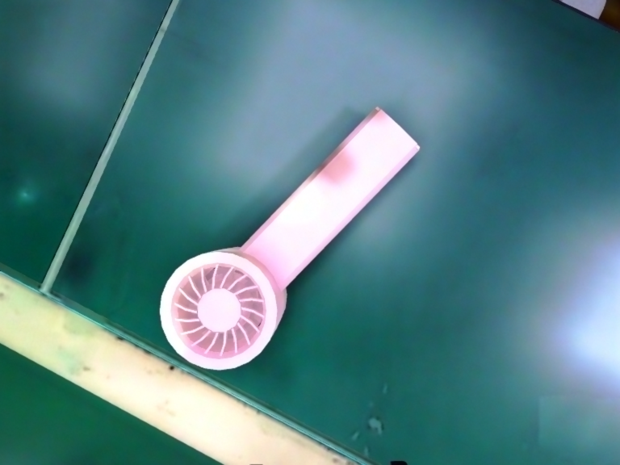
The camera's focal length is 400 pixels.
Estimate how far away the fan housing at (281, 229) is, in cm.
21.2
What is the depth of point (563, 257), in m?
0.24
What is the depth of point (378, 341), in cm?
24.8
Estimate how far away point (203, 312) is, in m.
0.20
